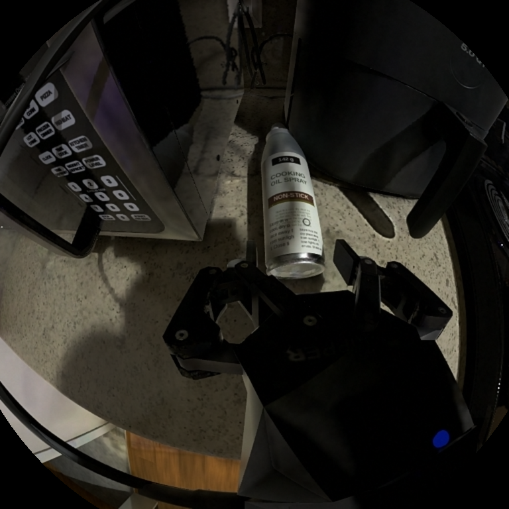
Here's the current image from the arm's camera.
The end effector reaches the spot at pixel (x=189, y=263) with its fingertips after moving 10.1 centimetres to the left, 3.0 centimetres down and 2.5 centimetres forward.
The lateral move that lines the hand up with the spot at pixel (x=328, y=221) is 5.0 centimetres to the right.
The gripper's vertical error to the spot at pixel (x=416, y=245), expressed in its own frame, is 1.2 centimetres down.
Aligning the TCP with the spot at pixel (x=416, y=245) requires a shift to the right.
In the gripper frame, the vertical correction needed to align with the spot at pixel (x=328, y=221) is 0.5 centimetres up.
